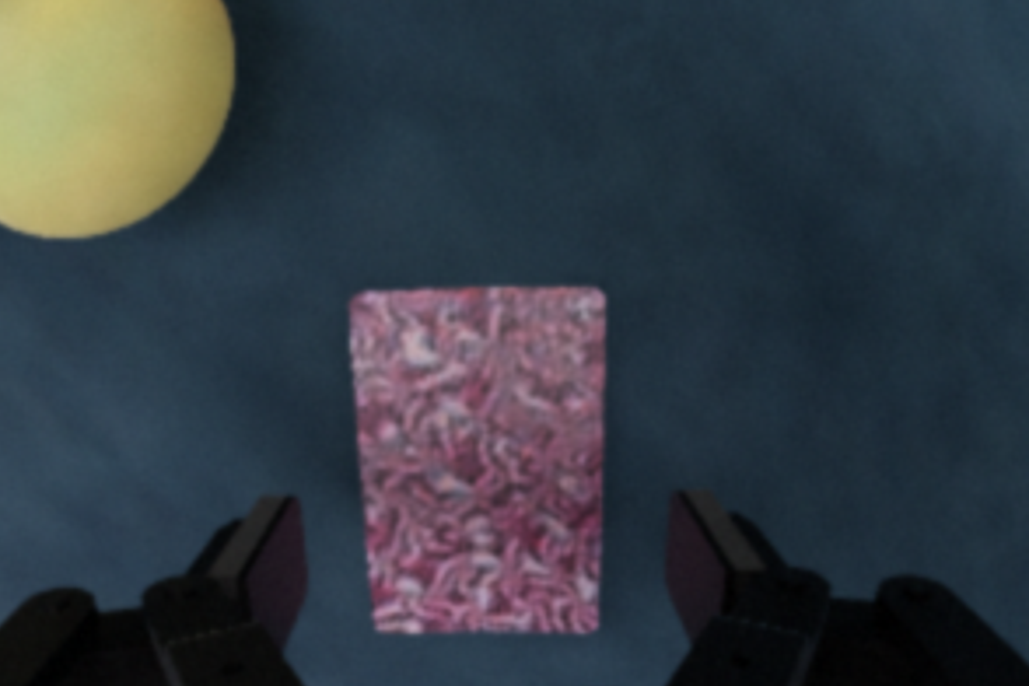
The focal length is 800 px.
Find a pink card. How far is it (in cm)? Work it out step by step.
Location: (432, 372)
Endpoints: (360, 460), (602, 460)
Apparent size = 602 - 360 = 242 px
Real size ≈ 5.5 cm
Distance = focal length × real size / apparent size = 800 × 5.5 / 242 = 18.2 cm
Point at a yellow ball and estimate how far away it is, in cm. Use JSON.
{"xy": [92, 120], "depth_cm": 10.9}
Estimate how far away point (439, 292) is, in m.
0.172
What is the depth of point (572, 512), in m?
0.183
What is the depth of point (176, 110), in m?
0.120
